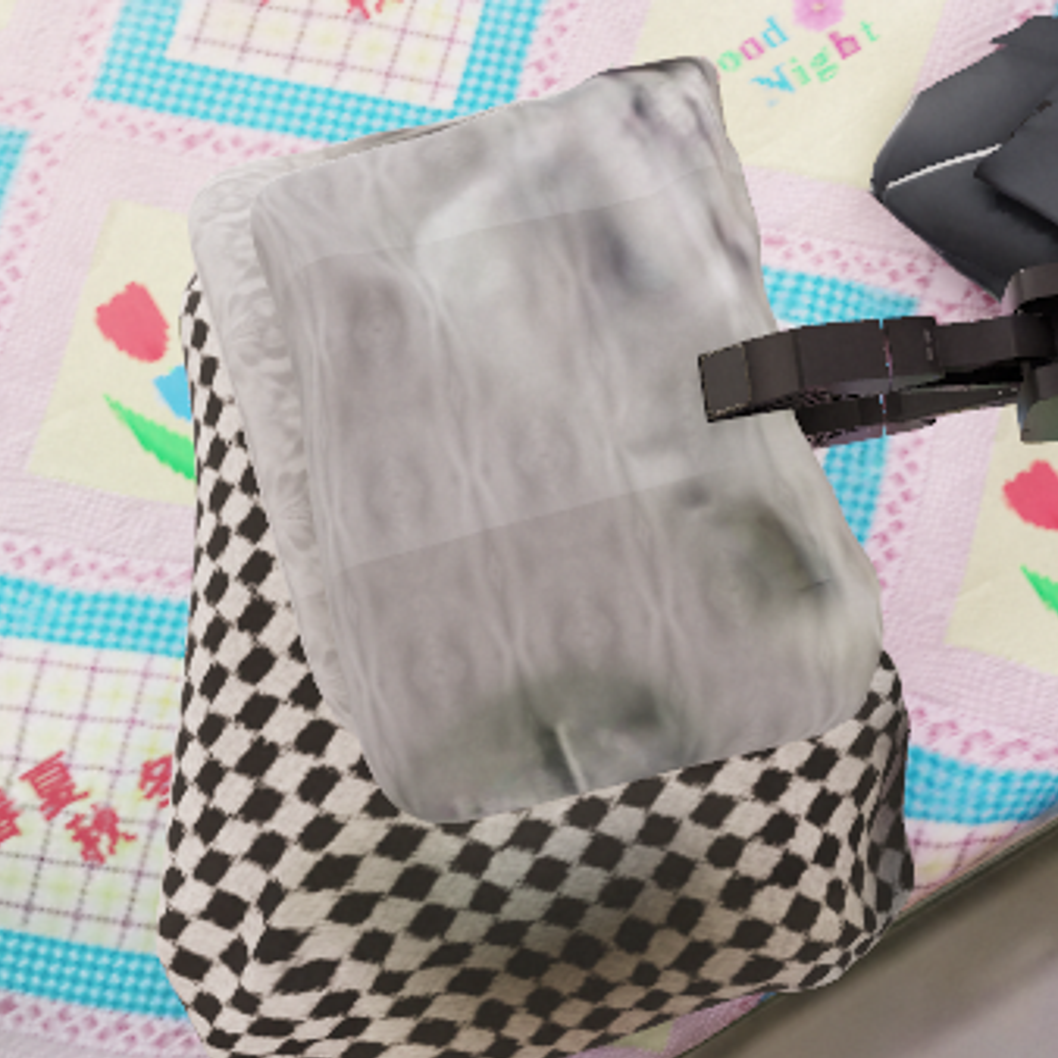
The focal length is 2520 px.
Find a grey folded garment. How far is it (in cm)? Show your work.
Position in the image: (367, 345)
Edge pixels: (451, 119), (638, 779)
Span in pixels = √((638 − 451)² + (779 − 119)²) = 686 px
Physical span ≈ 27.8 cm
Depth = focal length × physical span ÷ span in pixels = 2520 × 27.8 ÷ 686 = 102.1 cm
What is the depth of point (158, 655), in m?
1.299
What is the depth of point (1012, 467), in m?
1.324
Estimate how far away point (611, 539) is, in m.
1.014
